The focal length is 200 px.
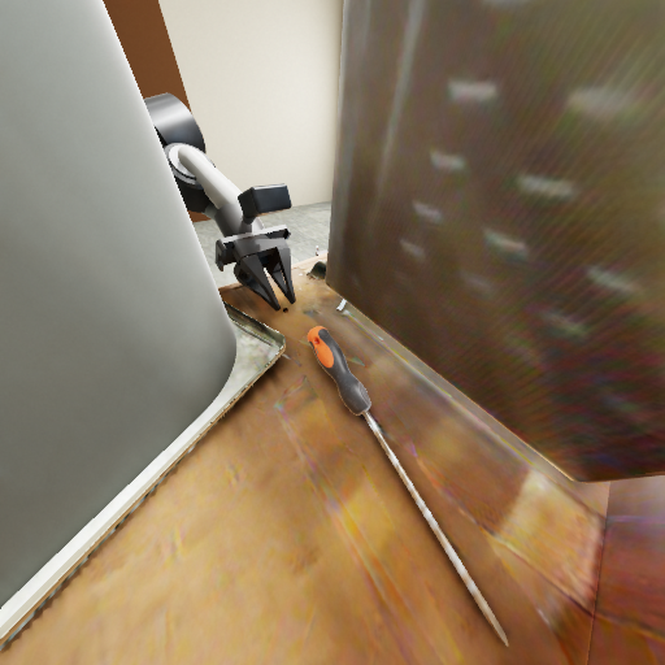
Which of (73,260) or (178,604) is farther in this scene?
(178,604)

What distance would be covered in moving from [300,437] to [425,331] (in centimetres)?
15.8

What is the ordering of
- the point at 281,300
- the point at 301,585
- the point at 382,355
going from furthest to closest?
1. the point at 281,300
2. the point at 382,355
3. the point at 301,585

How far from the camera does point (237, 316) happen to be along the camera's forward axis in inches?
10.60

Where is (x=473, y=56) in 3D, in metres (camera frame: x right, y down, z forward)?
(0.073, -0.144, 0.106)

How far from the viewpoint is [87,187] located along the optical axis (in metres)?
0.080

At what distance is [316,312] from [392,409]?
0.581ft

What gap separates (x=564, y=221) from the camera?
107 millimetres

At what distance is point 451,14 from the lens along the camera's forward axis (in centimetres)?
10.6

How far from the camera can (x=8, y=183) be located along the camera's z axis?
0.208ft

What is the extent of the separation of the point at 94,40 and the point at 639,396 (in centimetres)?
30.0

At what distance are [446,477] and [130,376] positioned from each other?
0.246 meters

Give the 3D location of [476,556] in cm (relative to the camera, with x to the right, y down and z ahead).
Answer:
(10.2, 15.9, 14.5)

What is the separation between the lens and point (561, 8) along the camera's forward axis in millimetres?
83

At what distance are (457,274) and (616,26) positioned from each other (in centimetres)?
10.8

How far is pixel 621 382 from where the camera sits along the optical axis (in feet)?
0.379

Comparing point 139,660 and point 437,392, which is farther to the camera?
point 437,392

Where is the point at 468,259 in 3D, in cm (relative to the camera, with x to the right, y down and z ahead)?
(9.9, -5.3, 14.8)

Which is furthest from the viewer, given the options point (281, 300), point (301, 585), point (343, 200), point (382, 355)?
point (281, 300)

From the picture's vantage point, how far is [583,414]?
5.31 inches

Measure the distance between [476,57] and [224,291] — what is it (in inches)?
13.89

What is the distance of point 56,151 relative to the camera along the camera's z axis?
70 mm

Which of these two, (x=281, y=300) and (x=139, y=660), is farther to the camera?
(x=281, y=300)
